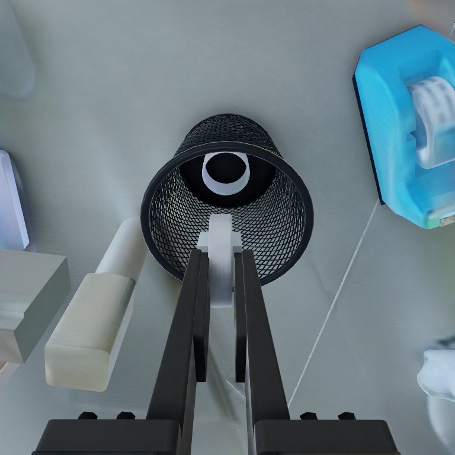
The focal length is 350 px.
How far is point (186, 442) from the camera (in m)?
0.084
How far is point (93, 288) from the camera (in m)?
0.210
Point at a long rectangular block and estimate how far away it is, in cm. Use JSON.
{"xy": [84, 345], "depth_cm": 17.4}
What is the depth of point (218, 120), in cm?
22.8
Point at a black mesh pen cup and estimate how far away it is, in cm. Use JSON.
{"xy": [259, 160], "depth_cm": 26.3}
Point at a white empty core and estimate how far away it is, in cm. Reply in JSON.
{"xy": [214, 186], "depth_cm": 26.2}
